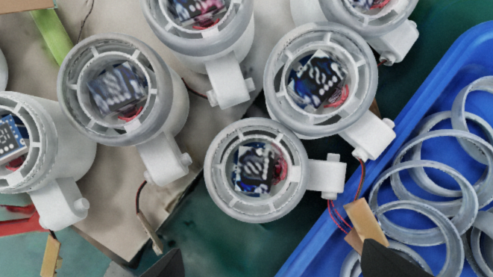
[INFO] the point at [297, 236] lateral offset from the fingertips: right by 1.0 in
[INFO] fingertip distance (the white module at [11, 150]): 6.0 in
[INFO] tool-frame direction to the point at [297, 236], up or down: down
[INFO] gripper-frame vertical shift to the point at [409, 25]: up by 3.2 in
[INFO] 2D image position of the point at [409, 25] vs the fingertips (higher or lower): higher
